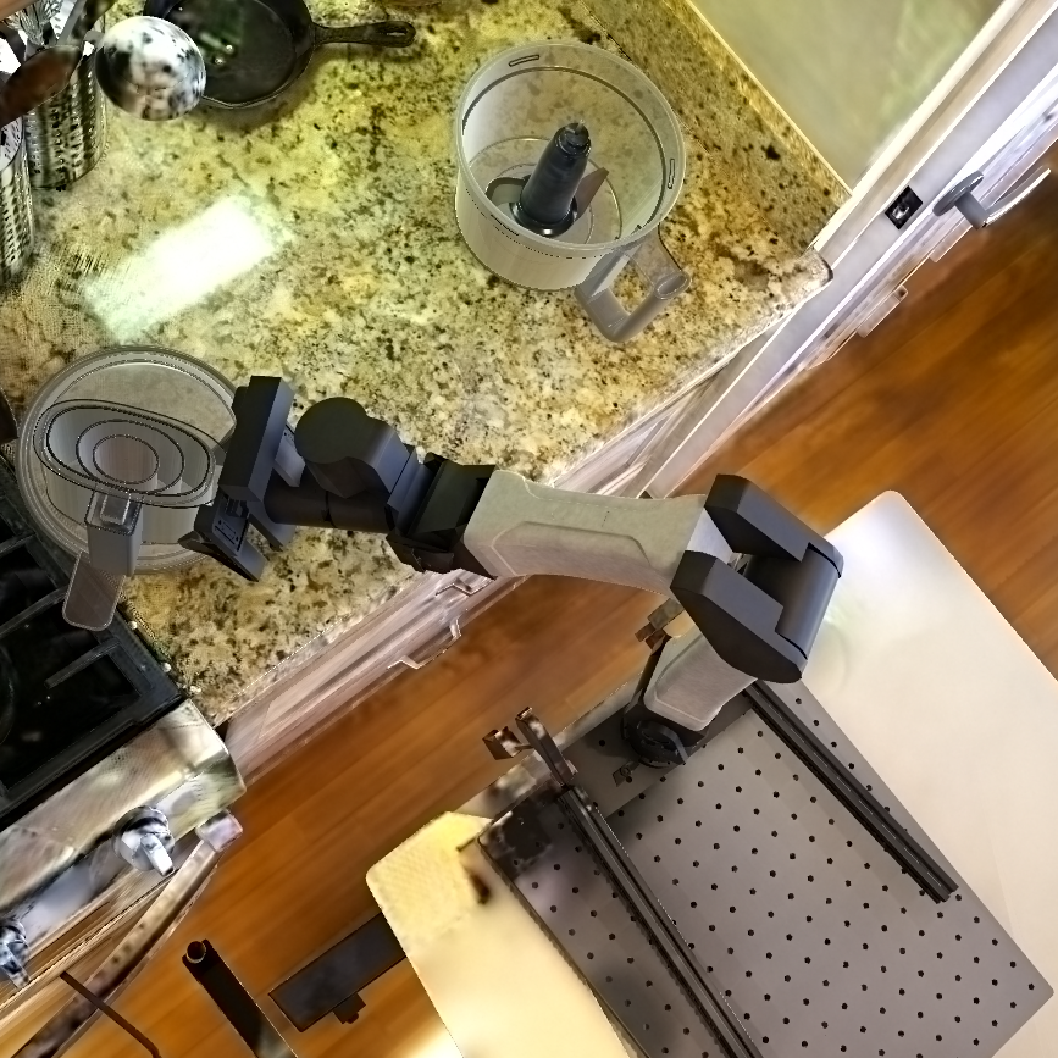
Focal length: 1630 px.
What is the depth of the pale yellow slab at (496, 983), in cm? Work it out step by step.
Actual size ~ 12.0 cm
Edges: (439, 1016), (561, 948)
Size in the image = sqrt((561 - 439)**2 + (1016 - 948)**2) = 140 px
Distance from the camera = focal length * actual size / size in the image = 1630 * 12.0 / 140 = 139.7 cm
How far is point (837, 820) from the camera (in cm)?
148.7
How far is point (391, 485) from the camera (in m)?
1.184
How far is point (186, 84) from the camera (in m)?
1.286
